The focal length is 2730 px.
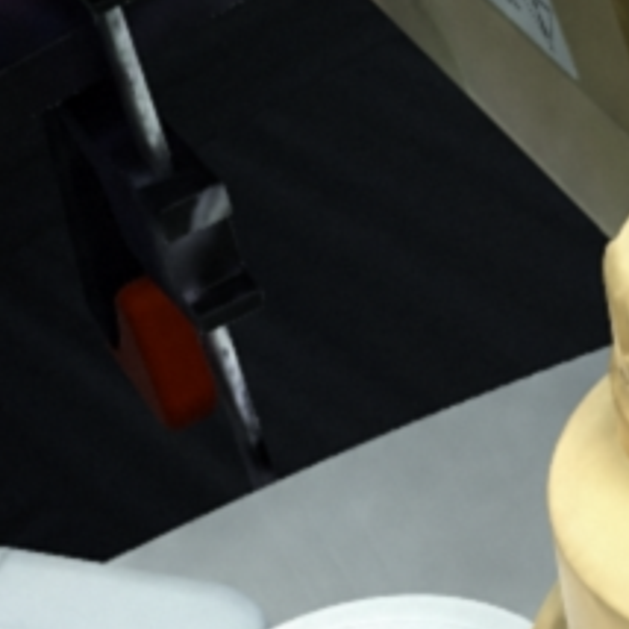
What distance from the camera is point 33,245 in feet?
7.713

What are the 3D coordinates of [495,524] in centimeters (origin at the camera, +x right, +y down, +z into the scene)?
(5.1, 5.9, 76.4)

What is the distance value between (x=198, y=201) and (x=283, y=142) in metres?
1.650

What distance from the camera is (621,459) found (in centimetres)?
32.6

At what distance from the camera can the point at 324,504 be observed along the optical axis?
2.585 ft

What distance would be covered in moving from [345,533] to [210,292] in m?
0.079

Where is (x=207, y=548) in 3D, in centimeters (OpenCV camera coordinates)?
(-3.1, 6.7, 78.4)

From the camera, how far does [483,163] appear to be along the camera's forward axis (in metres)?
2.295

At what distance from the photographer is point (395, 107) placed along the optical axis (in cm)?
240.0

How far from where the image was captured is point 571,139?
0.544 meters

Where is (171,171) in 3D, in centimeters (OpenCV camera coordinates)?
(-4.0, -4.0, 75.8)

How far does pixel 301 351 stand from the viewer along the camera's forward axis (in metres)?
2.135

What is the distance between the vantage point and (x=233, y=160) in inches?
94.09

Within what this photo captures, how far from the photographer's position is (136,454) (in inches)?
81.66

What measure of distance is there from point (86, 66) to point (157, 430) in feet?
4.434
